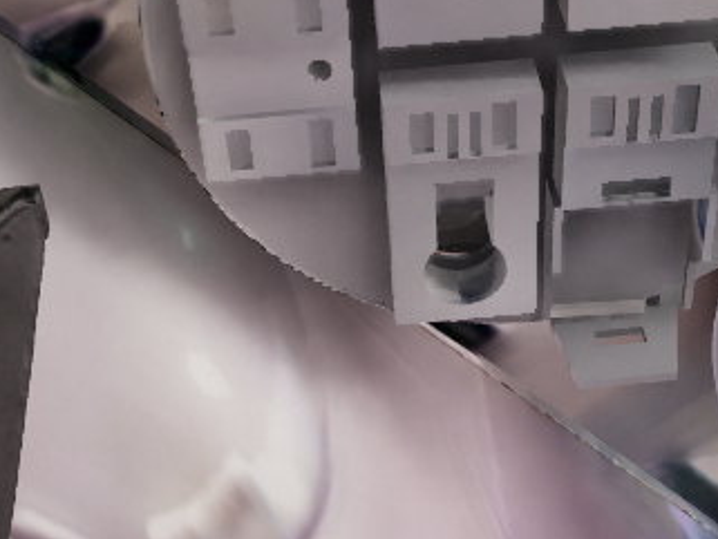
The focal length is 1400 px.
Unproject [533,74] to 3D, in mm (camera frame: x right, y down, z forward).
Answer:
(23, -25, 184)

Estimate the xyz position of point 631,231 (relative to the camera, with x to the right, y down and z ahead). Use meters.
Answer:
(0.040, -0.006, 0.207)

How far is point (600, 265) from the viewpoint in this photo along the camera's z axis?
0.210 meters

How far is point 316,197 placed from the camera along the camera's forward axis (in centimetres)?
20.0

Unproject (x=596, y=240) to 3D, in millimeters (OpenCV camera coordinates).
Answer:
(35, -4, 208)

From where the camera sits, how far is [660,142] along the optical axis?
0.618 feet

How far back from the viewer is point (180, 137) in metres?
0.192

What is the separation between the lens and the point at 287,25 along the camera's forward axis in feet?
0.568

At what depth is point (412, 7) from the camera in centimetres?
17.4

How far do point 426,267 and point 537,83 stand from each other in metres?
0.036

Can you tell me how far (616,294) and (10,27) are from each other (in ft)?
0.343

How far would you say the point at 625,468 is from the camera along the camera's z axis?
294 millimetres

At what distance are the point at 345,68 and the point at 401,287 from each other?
0.122 feet

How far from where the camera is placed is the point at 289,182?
198 millimetres

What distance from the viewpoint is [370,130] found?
0.193 metres
